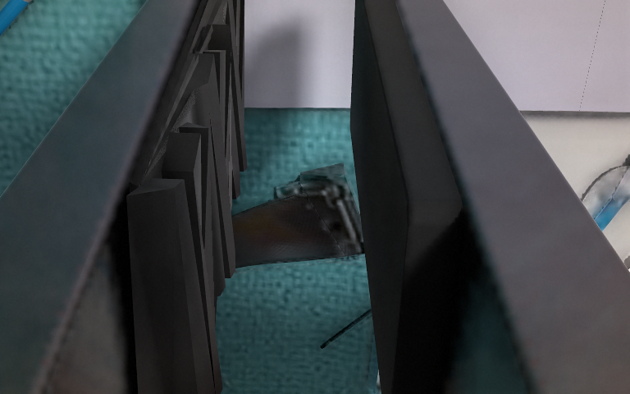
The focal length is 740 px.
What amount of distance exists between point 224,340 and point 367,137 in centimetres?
10.5

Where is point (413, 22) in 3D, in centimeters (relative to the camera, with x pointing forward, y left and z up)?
(6.4, -0.8, 1.5)

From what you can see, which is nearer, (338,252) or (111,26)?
(111,26)

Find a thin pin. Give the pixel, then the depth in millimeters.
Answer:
(348, 326), 157 millimeters

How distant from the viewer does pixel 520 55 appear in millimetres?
121

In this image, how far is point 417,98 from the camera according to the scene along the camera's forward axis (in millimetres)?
52

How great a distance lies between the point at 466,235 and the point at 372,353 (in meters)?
0.127

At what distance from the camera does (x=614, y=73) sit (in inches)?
4.82

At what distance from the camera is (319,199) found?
13.7 cm

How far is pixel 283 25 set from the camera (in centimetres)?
11.8

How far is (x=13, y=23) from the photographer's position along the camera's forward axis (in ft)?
0.408

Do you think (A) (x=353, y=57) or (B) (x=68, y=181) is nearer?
(B) (x=68, y=181)

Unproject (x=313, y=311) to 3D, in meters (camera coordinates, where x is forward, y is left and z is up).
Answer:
(0.157, 0.000, -0.024)

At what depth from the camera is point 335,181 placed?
0.135m

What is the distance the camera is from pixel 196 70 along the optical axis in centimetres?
5.6

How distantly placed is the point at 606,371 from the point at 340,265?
0.122 metres

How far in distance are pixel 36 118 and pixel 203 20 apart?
0.265ft

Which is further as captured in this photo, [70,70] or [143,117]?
[70,70]
